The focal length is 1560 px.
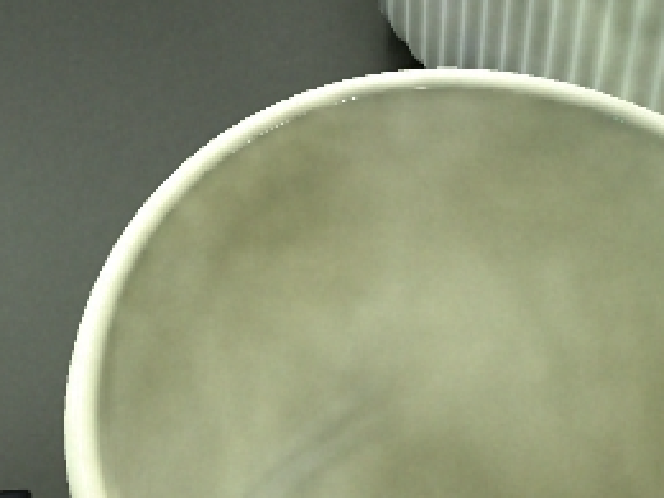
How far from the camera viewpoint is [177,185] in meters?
0.160

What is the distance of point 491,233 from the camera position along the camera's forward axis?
0.616 ft

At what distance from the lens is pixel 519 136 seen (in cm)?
17.5

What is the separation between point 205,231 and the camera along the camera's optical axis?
6.55 inches

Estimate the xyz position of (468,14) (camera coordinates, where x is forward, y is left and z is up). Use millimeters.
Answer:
(278, -24, 42)

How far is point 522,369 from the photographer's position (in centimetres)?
20.7

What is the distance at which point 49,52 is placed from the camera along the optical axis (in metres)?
0.316

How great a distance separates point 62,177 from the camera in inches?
11.72

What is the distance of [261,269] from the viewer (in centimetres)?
18.0

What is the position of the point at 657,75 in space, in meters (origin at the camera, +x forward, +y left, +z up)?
(0.227, -0.047, 0.025)

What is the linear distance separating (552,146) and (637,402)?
0.040 metres

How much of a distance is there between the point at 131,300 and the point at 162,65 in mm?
166

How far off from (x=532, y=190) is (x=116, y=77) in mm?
151
